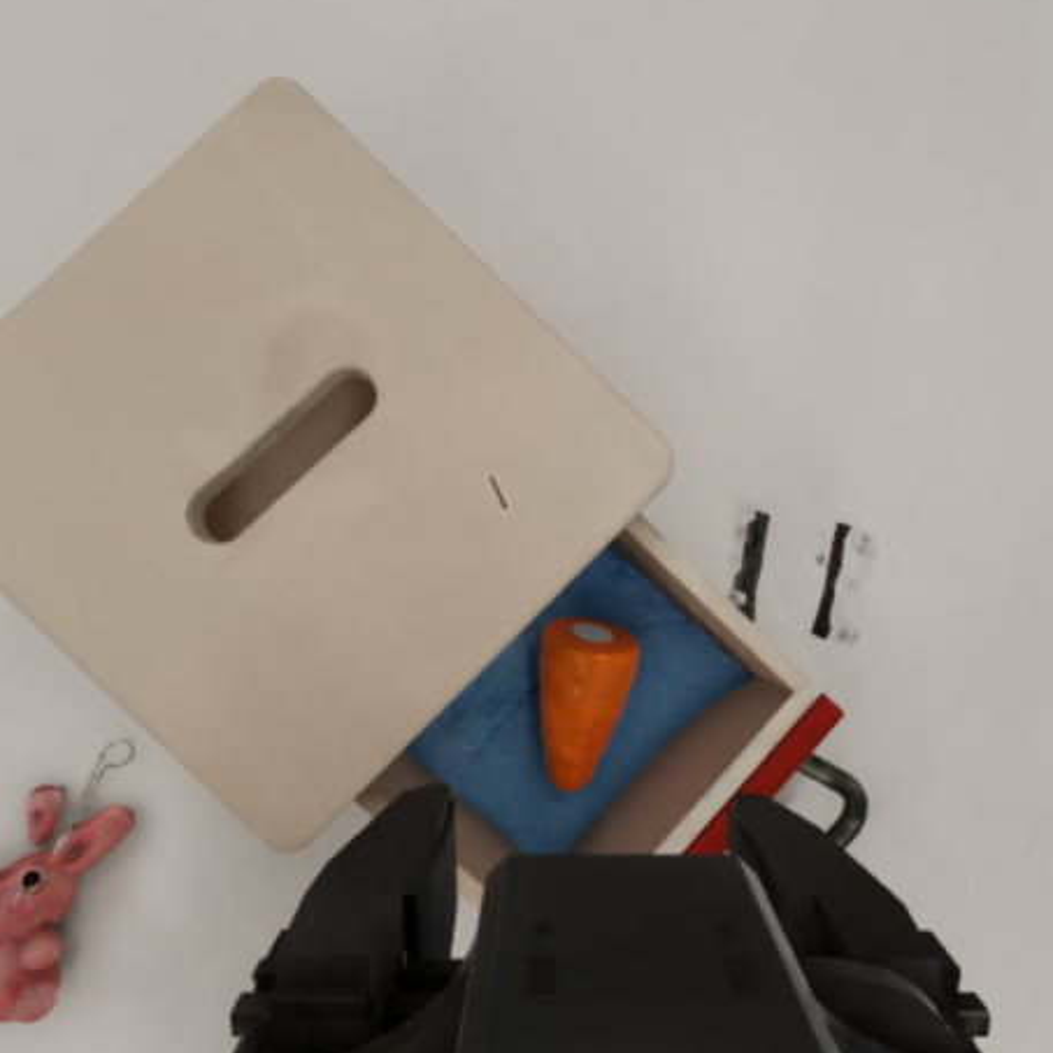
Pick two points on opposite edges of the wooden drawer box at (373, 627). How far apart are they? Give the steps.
Real size ≈ 14.9 cm
Endpoints: (212, 794), (608, 385)
Size in the image = √((608 − 212)² + (794 − 385)²) = 569 px
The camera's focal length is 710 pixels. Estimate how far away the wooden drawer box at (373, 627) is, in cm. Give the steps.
Depth = focal length × real size / size in the image = 710 × 14.9 / 569 = 18.6 cm
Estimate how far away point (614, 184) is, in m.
0.311
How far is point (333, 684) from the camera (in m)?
0.184
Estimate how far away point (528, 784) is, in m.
0.247
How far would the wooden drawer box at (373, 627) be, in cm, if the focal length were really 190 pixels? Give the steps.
Depth = focal length × real size / size in the image = 190 × 14.9 / 569 = 5.0 cm
